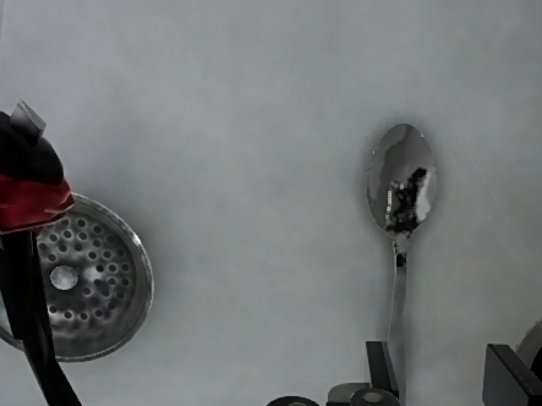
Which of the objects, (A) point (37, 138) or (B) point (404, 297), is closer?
(A) point (37, 138)

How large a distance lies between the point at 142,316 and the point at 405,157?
0.482ft

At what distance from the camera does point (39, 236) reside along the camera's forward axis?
236mm

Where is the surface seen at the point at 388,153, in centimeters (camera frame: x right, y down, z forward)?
(5.9, -2.4, 23.7)

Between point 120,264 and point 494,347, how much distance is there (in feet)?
0.560

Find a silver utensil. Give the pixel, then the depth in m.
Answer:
(397,153), 0.238 m

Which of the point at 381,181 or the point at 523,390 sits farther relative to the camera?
the point at 381,181

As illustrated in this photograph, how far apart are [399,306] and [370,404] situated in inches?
5.45

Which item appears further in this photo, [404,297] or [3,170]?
[404,297]

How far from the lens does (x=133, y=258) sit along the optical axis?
0.761ft

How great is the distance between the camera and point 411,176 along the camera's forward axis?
24.0 cm

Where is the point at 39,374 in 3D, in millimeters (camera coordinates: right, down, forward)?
(-46, 34, 98)

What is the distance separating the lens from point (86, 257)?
23.7 cm

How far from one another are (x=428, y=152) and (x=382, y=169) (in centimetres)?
2.4

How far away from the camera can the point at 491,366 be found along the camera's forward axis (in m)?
0.145

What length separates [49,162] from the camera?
7.4cm

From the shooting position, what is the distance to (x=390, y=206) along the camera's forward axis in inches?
9.57

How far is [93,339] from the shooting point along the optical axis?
23.5cm
